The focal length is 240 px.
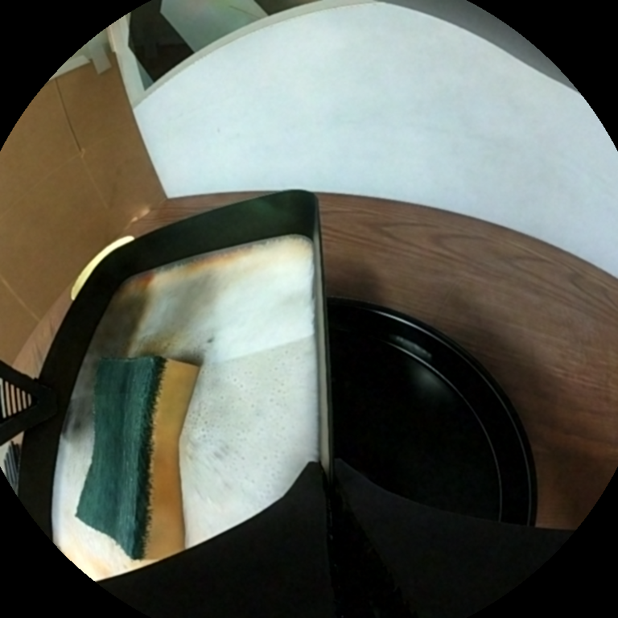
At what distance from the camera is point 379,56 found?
19.5 centimetres

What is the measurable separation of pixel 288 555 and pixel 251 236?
15.0 centimetres

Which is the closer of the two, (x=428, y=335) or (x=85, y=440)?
(x=85, y=440)

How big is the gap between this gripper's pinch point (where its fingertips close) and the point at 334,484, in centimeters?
3.1

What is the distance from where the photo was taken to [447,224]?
1.019ft

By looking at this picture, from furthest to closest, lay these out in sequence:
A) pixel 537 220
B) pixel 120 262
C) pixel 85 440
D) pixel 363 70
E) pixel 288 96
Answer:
pixel 288 96
pixel 537 220
pixel 363 70
pixel 120 262
pixel 85 440

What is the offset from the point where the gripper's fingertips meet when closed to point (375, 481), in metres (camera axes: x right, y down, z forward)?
(0.040, 0.061, 0.062)

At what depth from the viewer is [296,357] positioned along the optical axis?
0.319 feet

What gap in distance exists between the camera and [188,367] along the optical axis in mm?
95

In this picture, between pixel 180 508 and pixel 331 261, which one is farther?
pixel 331 261

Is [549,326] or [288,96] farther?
[288,96]

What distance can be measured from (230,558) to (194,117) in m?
0.664

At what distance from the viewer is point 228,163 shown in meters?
0.472

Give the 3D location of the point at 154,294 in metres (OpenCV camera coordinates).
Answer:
(-0.112, -0.010, 0.148)

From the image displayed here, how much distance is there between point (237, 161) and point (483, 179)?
0.494 m

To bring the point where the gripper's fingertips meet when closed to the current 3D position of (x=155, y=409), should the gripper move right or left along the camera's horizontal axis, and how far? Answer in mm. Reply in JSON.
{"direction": "left", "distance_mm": 65}

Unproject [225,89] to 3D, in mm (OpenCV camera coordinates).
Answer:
(-168, -443, 317)

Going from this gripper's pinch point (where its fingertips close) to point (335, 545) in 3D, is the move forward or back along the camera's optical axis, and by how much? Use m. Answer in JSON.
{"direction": "back", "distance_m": 0.034}

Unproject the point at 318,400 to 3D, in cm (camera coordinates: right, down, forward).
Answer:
(0.3, 3.2, 7.9)

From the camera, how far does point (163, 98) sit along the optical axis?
1.181ft

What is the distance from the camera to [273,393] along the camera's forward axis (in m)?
0.090

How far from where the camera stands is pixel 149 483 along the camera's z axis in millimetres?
58

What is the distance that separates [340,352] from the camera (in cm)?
19.8

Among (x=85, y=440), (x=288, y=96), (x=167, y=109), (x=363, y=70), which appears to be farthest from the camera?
(x=167, y=109)

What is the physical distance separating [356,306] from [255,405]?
137mm

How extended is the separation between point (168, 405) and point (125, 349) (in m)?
0.073

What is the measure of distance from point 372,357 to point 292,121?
0.417 meters
